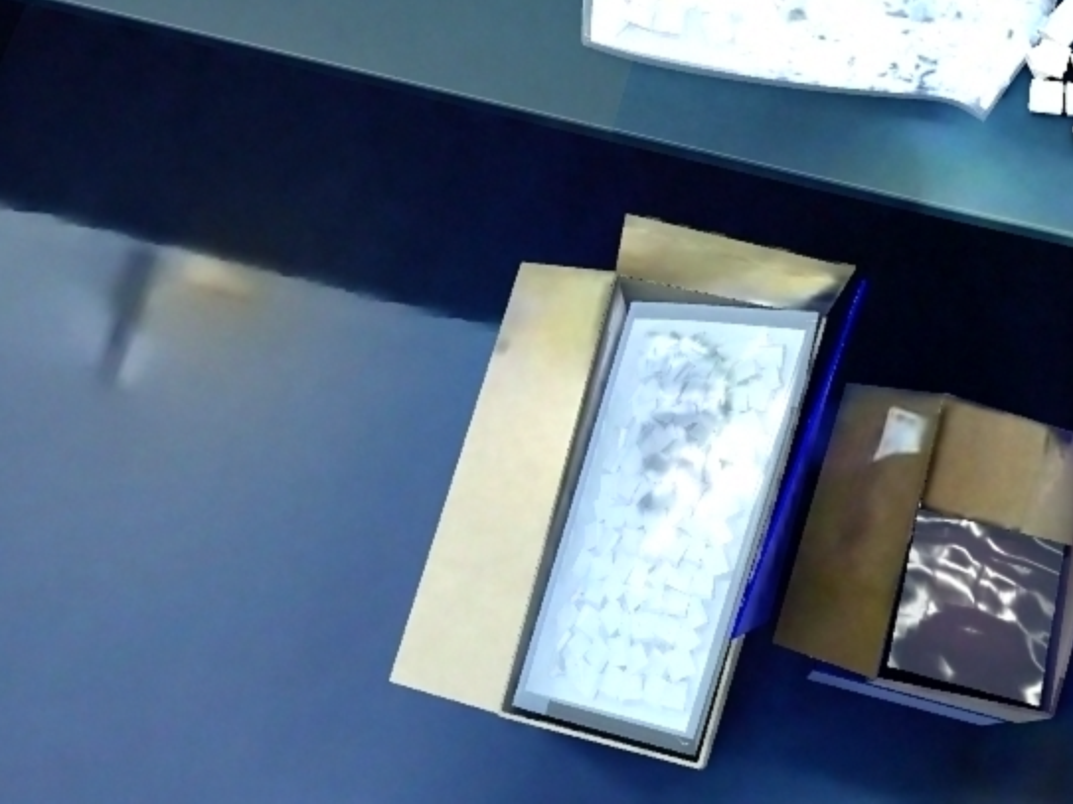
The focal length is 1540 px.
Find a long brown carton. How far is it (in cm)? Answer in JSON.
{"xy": [619, 498], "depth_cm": 177.0}
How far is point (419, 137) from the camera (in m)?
2.376
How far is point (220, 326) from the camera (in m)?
2.282
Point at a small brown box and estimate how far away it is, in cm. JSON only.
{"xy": [898, 528], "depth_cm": 176.1}
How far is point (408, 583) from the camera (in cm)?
215.6
